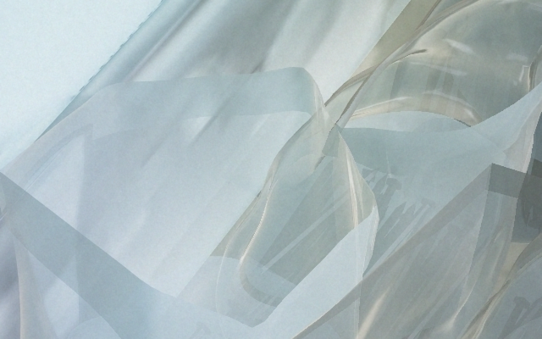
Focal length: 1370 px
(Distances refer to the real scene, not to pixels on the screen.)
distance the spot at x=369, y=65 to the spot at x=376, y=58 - 0.5 cm.
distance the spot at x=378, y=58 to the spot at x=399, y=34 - 1.6 cm.
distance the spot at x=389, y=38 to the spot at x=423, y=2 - 2.5 cm.
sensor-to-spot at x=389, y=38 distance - 57.0 cm.
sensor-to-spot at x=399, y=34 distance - 57.1 cm.
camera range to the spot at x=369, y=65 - 56.2 cm.
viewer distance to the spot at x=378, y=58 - 56.4 cm.
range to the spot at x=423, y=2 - 58.1 cm.
